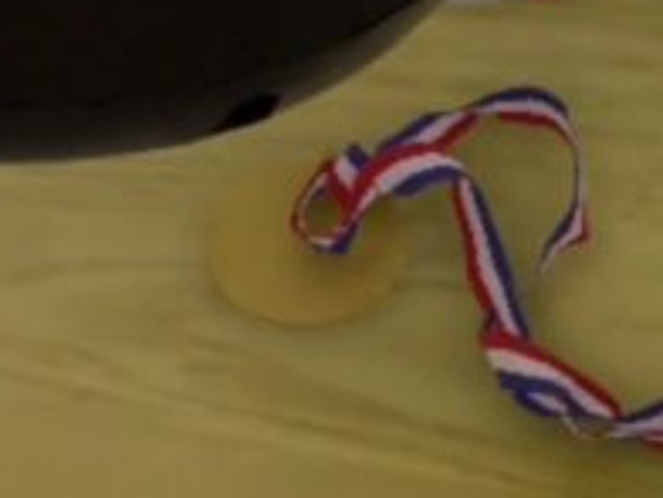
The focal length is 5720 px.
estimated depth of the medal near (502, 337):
106.5 centimeters
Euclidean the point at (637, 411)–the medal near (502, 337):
2.9 centimeters
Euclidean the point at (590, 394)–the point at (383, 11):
56.4 centimeters
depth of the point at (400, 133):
111.4 centimeters
